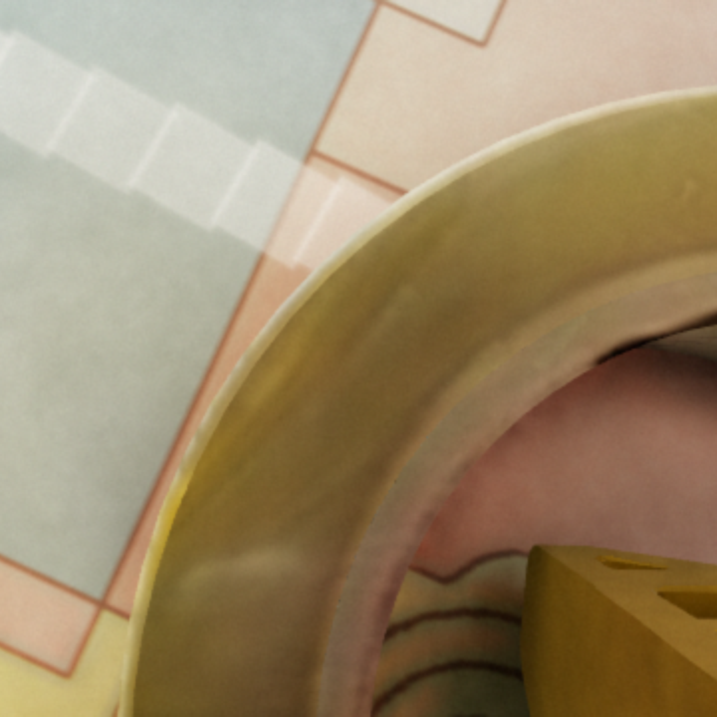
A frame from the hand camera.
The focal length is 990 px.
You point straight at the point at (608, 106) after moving 36 mm right and 46 mm up.
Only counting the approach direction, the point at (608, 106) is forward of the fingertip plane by 7 mm.
